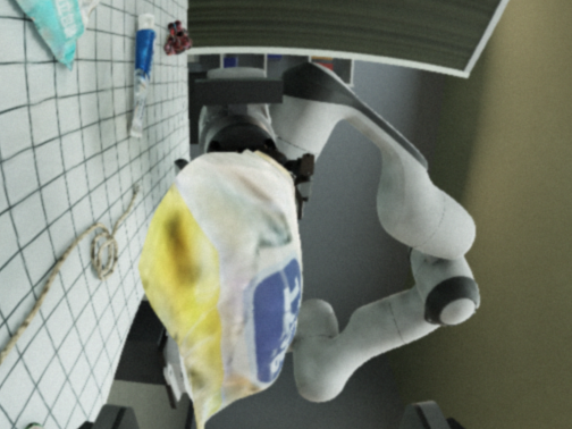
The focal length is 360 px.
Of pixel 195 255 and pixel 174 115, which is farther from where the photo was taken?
pixel 174 115

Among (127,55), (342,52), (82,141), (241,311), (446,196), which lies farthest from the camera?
(342,52)

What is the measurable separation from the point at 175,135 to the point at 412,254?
1.904 ft

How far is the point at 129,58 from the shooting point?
471 mm

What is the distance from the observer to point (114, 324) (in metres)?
0.44

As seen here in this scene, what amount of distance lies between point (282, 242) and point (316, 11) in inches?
46.30

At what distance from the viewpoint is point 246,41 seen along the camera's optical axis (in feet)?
3.86

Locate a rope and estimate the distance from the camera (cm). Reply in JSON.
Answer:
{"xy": [77, 240], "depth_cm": 33.5}

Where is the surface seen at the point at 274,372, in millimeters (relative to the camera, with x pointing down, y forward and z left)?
(61, 128, 4)

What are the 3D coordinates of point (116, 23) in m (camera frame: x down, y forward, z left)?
(-0.267, 0.404, 0.225)

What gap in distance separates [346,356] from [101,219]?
1.753 ft

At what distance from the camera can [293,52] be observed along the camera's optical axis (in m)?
1.22

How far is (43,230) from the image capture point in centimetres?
27.9

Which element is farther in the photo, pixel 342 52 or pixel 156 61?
pixel 342 52

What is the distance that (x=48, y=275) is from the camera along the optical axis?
284 millimetres

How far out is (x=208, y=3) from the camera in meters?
1.02

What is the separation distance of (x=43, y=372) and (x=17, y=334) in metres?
0.07

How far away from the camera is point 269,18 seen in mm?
1090
